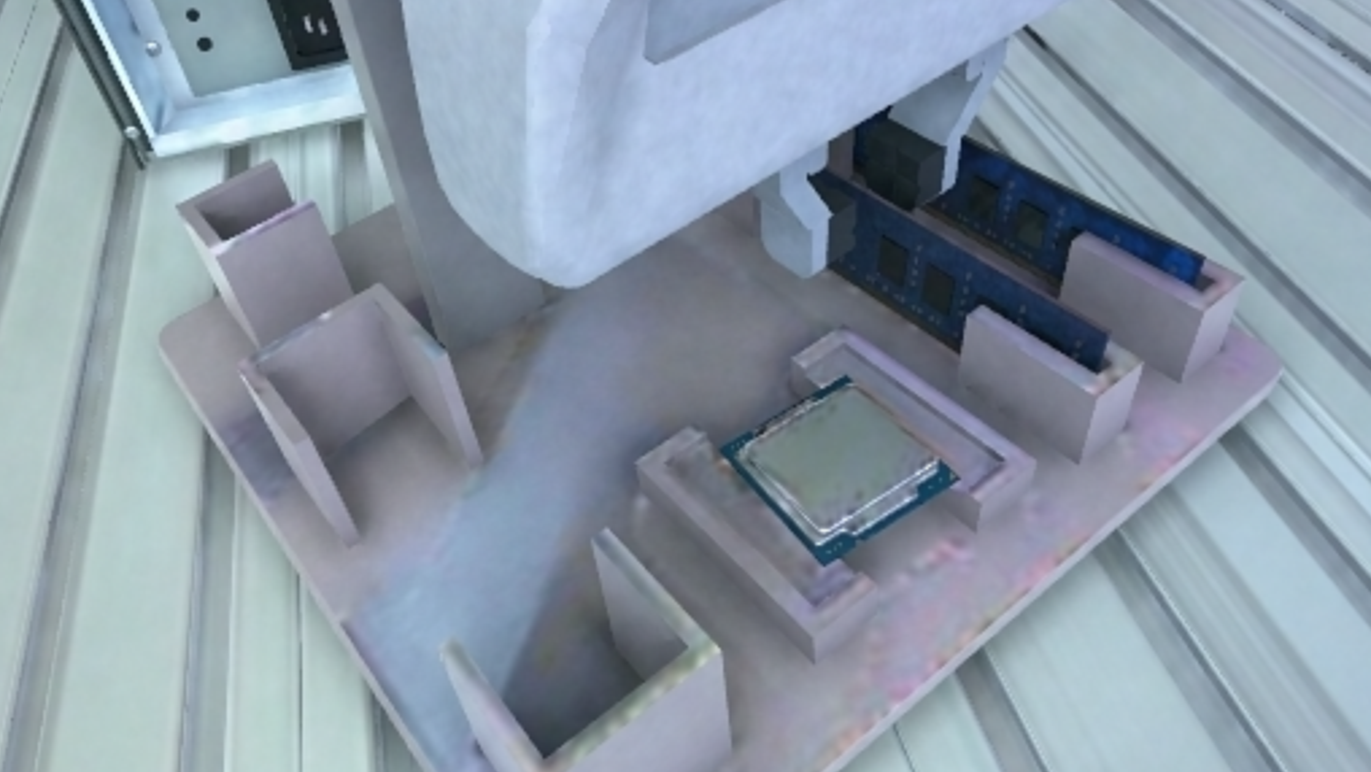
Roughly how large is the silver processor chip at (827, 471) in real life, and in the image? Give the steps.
Actual size ≈ 3.5 cm
Opposite edges: (772, 508), (903, 423)
Size in pixels = √((903 − 772)² + (508 − 423)²) = 156 px
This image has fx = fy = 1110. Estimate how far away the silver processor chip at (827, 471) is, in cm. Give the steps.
Distance = focal length × actual size ÷ size in pixels = 1110 × 3.5 ÷ 156 = 24.9 cm
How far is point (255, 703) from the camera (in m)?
0.241
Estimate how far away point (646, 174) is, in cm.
19.8
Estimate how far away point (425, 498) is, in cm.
26.6
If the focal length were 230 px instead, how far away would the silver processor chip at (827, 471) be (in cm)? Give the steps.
Distance = focal length × actual size ÷ size in pixels = 230 × 3.5 ÷ 156 = 5.2 cm
